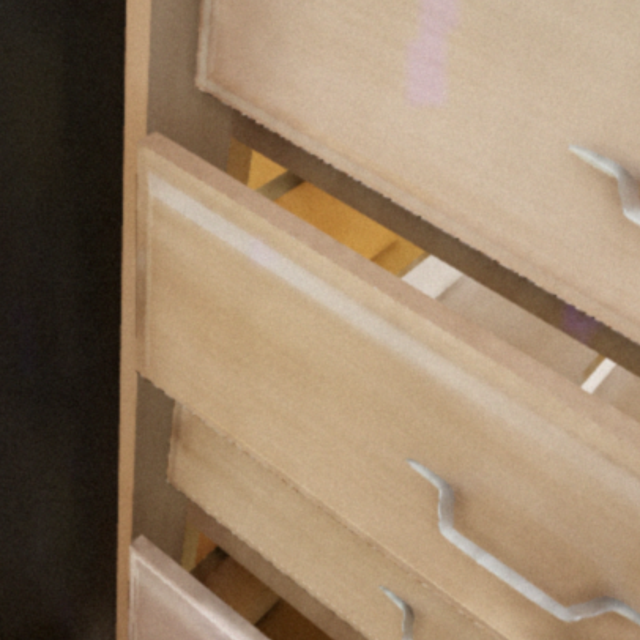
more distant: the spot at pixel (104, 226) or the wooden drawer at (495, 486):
The spot at pixel (104, 226).
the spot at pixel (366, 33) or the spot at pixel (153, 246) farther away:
The spot at pixel (153, 246).
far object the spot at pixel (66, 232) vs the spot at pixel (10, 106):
The spot at pixel (66, 232).
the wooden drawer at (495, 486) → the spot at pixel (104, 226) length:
11 inches.
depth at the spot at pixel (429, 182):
14 inches.
